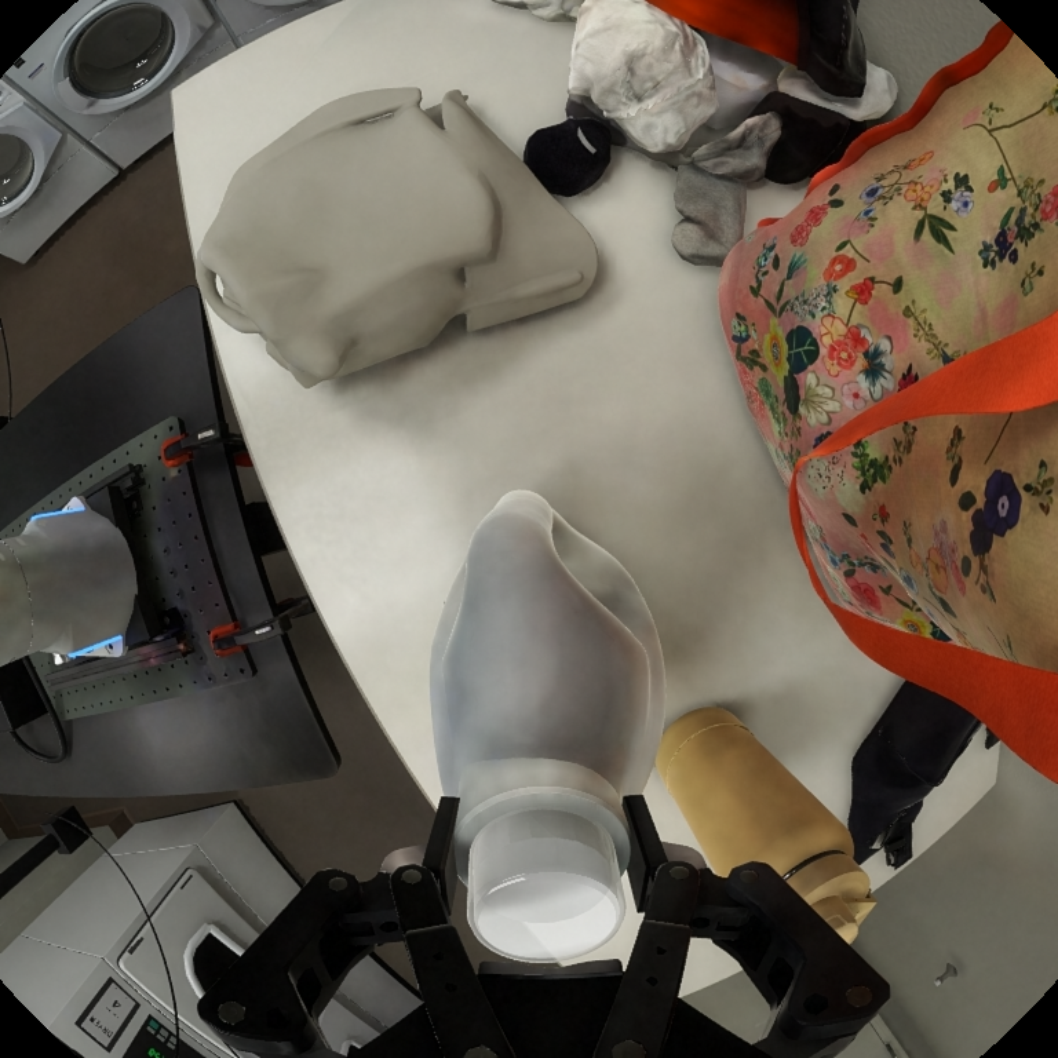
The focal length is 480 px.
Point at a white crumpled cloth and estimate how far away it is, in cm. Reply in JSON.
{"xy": [624, 73], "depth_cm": 24.8}
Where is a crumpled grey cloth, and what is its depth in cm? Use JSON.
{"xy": [748, 148], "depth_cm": 32.2}
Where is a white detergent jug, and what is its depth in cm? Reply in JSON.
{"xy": [535, 628], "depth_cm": 15.4}
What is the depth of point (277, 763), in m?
0.461
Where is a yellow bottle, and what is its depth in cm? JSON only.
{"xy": [701, 762], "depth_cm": 33.4}
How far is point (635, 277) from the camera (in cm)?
38.1
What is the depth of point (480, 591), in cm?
16.6
